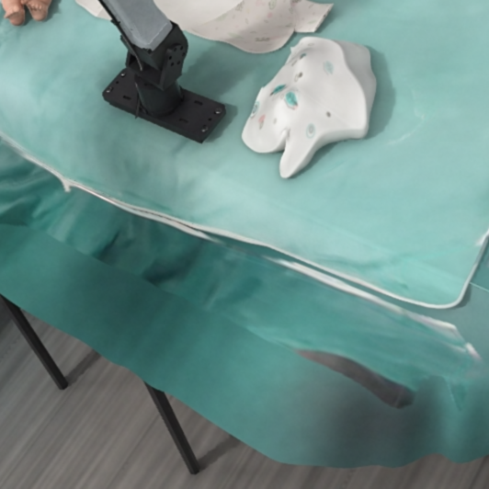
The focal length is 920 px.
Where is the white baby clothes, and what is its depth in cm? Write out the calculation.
Location: (310, 81)
Edge pixels: (274, 77), (360, 138)
Size in pixels = √((360 - 274)² + (138 - 77)²) = 105 px
Physical size ≈ 15.6 cm
Depth = focal length · physical size / size in pixels = 920 · 15.6 / 105 = 136.7 cm
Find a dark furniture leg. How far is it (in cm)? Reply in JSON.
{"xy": [17, 319], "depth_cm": 169.7}
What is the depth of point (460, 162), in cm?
127.1
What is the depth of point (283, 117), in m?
1.320
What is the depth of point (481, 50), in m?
1.393
